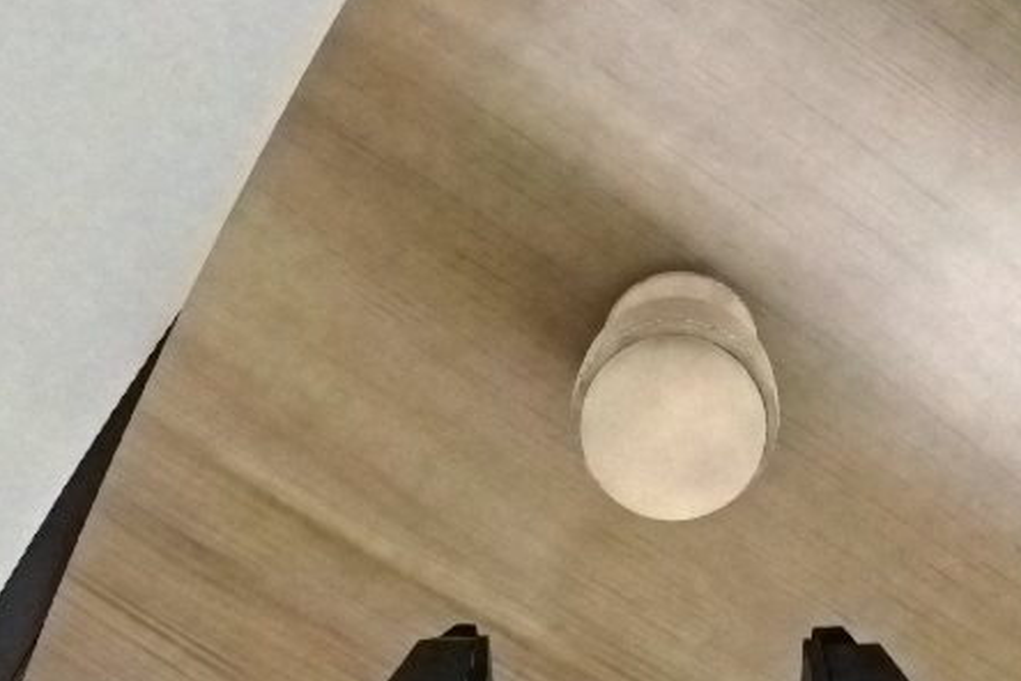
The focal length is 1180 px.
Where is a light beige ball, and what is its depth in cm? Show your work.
Location: (670, 426)
Endpoints: (579, 427), (765, 427)
Apparent size = 765 − 579 = 186 px
Physical size ≈ 4.0 cm
Depth = focal length × physical size ÷ apparent size = 1180 × 4.0 ÷ 186 = 25.4 cm
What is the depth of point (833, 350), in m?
0.32
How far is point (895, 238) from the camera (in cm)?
30.2
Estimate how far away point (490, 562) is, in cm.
34.5
